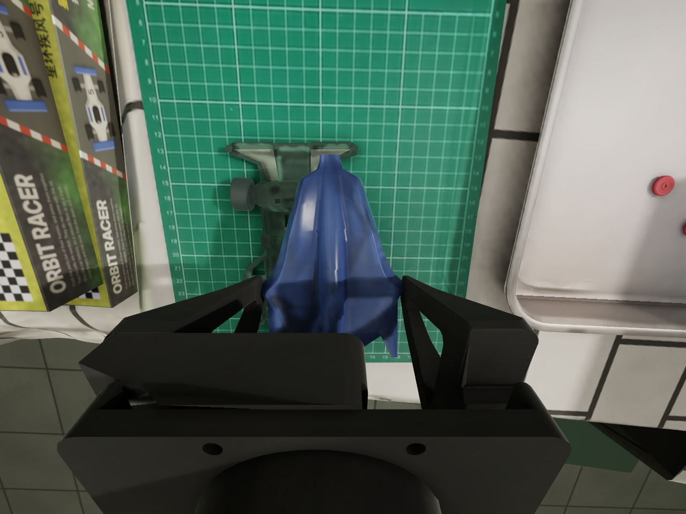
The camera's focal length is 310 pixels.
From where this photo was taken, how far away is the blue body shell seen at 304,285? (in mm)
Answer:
157 mm
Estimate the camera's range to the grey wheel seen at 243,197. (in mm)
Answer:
189 mm
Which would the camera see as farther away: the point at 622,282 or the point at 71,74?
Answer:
The point at 622,282
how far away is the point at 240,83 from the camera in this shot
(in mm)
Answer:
190 mm
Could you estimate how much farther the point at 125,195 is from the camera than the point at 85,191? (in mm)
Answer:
34 mm
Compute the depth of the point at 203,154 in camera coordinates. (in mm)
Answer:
201 mm
